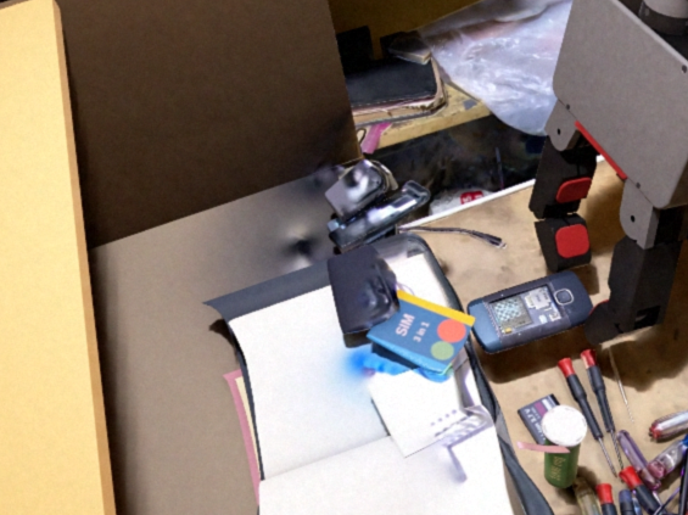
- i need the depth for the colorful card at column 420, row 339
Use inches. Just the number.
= 23.7
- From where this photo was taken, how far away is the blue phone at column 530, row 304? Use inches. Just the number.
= 29.6
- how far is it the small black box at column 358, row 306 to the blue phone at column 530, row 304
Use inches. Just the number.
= 8.4
